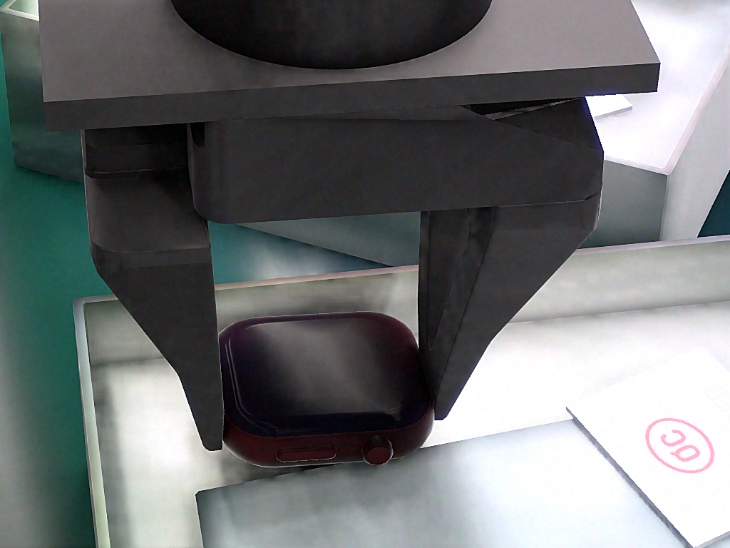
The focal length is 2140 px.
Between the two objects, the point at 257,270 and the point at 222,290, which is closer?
the point at 222,290

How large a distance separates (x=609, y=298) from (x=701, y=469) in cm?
7.1

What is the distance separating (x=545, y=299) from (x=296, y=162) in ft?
0.42

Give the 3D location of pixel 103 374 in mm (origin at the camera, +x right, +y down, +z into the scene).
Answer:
(-56, 22, 462)

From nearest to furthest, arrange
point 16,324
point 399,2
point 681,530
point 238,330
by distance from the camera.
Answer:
point 399,2, point 681,530, point 238,330, point 16,324

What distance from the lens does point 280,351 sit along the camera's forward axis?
437 millimetres

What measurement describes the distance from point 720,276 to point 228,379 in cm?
12.0

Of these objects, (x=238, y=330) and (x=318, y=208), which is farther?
(x=238, y=330)

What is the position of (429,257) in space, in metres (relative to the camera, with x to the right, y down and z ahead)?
(0.013, -0.003, 0.429)

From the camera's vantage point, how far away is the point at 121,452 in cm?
44.3

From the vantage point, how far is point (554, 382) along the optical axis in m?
0.46

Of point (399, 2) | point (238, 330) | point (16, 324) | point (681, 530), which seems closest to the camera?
point (399, 2)

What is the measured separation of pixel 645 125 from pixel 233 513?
0.17m

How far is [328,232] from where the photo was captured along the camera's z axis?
21.41 inches

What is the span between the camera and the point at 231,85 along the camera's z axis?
0.35 meters

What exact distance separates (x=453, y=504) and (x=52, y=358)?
0.443 ft

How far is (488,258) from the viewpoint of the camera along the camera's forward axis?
381 mm

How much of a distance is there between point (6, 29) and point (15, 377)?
96mm

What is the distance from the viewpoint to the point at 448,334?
0.41 metres

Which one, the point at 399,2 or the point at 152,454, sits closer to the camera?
the point at 399,2

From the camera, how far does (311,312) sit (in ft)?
1.53

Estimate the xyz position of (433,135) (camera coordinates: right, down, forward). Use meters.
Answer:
(0.012, -0.023, 0.364)

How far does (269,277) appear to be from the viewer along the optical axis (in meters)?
0.54
